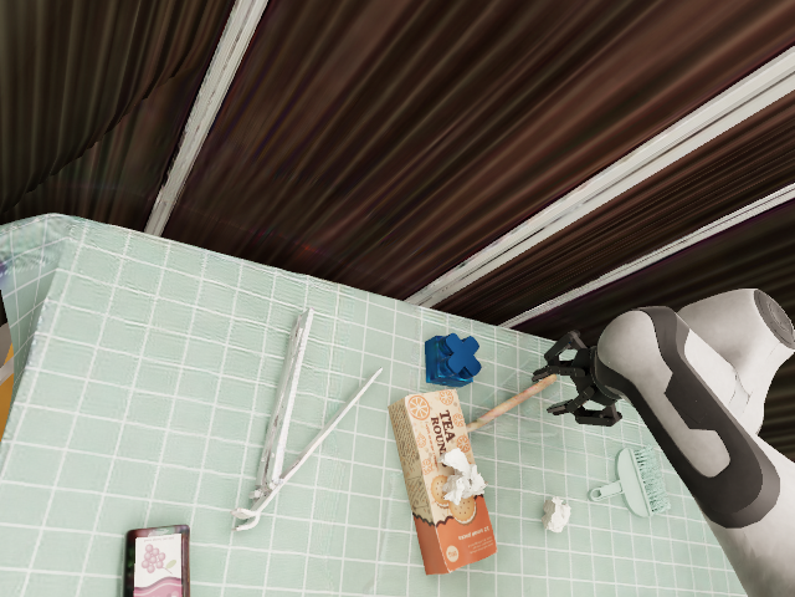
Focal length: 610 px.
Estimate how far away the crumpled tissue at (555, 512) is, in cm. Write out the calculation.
True size: about 5.1 cm
Opposite edges: (554, 532), (557, 496)
Apparent size = sqrt((557 - 554)^2 + (532 - 496)^2) = 36 px
Depth = focal length * true size / apparent size = 610 * 5.1 / 36 = 86.4 cm
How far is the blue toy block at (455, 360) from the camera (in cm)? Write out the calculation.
True size: about 7.9 cm
Opposite edges: (424, 360), (478, 360)
Apparent size = 478 - 424 = 54 px
Depth = focal length * true size / apparent size = 610 * 7.9 / 54 = 89.2 cm
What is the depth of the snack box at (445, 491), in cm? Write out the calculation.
True size: about 22.3 cm
Opposite edges: (423, 393), (462, 566)
Apparent size = sqrt((462 - 423)^2 + (566 - 393)^2) = 177 px
Depth = focal length * true size / apparent size = 610 * 22.3 / 177 = 76.9 cm
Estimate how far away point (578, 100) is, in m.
0.703
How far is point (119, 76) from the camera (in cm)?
62.4
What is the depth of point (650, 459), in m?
1.077
